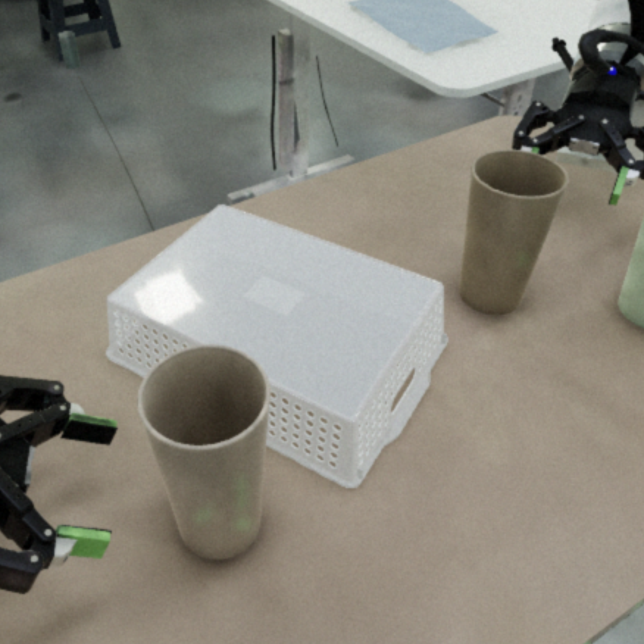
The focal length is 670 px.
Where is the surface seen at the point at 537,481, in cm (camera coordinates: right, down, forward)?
(17.6, 12.9, 59.7)

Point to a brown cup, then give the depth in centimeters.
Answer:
[497,222], 64.8 centimeters

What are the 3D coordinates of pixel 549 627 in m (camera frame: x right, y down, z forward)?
(0.156, 0.210, 0.514)

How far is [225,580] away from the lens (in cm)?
52.1

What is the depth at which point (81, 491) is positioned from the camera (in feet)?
1.855

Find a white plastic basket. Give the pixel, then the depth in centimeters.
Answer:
(334, 366), 57.8 centimeters

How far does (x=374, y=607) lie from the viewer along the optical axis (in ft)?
1.689

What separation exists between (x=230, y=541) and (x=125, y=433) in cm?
15.9

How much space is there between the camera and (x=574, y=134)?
77.3 cm

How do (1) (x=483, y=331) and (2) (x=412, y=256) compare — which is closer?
(1) (x=483, y=331)

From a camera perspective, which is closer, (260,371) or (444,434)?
(260,371)

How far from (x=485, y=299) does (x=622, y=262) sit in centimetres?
20.1

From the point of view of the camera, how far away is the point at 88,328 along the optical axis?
2.300 feet

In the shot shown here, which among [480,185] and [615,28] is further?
[615,28]

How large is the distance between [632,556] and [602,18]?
0.615 m

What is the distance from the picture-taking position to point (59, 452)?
591mm

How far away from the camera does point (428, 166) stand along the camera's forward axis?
3.130 ft

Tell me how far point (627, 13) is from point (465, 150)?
0.879 ft

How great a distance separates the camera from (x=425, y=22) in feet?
4.586
